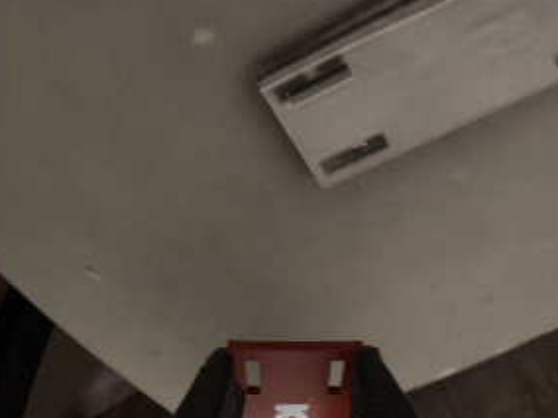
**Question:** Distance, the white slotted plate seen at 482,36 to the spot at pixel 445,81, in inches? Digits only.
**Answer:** 0.5

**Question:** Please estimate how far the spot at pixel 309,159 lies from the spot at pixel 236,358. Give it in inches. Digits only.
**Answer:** 1.7

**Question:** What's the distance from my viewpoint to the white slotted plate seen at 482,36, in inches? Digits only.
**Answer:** 3.2

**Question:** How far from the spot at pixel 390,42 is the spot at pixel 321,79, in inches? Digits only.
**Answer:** 0.6

